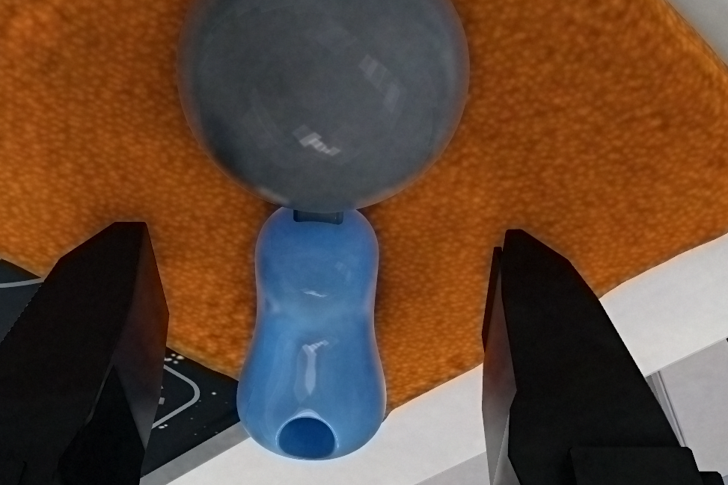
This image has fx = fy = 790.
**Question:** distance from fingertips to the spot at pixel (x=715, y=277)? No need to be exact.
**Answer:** 8 centimeters

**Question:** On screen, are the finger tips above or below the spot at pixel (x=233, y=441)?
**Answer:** above

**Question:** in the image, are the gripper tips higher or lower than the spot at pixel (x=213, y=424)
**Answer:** higher

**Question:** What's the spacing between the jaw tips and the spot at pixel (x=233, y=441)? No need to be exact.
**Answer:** 8 centimeters

